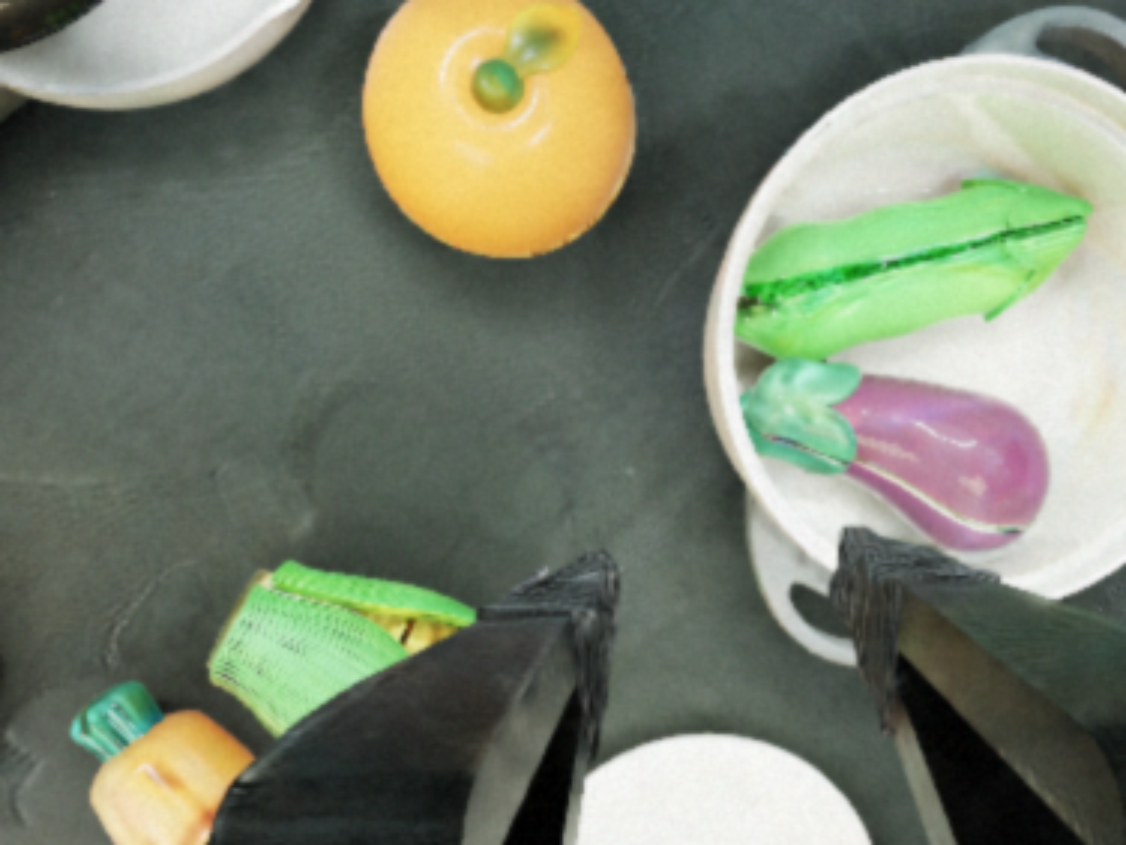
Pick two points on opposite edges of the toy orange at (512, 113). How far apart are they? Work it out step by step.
True span ~ 5.7 cm
Edges: (363, 113), (631, 113)
Span in pixels = 631 - 363 = 268 px
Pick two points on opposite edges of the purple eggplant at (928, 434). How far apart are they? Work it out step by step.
True span ~ 7.2 cm
Edges: (770, 368), (1051, 486)
Span in pixels = sqrt((1051 - 770)**2 + (486 - 368)**2) = 305 px
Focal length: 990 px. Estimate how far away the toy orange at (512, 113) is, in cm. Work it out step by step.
Distance from the camera = focal length * true span / span in pixels = 990 * 5.7 / 268 = 21.1 cm
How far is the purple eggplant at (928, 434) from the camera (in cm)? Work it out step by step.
Distance from the camera = focal length * true span / span in pixels = 990 * 7.2 / 305 = 23.4 cm
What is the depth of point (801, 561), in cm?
22.1
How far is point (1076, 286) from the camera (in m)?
0.262
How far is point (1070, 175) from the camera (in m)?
0.238
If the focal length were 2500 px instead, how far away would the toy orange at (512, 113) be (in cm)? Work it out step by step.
Distance from the camera = focal length * true span / span in pixels = 2500 * 5.7 / 268 = 53.2 cm
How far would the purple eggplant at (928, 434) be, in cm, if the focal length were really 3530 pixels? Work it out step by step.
Distance from the camera = focal length * true span / span in pixels = 3530 * 7.2 / 305 = 83.3 cm
